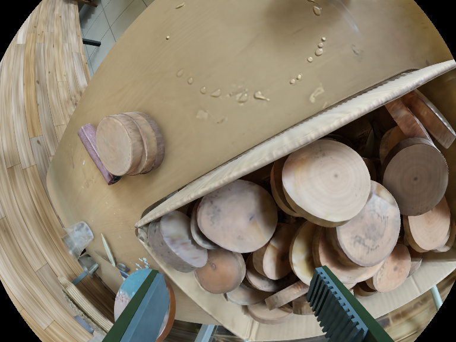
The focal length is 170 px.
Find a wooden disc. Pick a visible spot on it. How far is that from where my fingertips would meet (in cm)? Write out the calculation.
Where the fingertips would meet: at (241, 292), depth ≈ 7.5 cm
Wooden disc: at (231, 221), depth ≈ 14.5 cm
Ahead = object depth - fingertip depth = 14.5 - 7.5 = 7.0 cm
Right of the fingertips ≈ -0.4 cm
Down from the fingertips ≈ -2.0 cm
Straight-line distance = √(ahead² + right² + down²) = √(7.0² + (-0.4)² + (-2.0)²) = 7.3 cm
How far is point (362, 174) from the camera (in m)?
0.098
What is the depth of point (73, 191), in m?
0.339
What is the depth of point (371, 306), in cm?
12.7
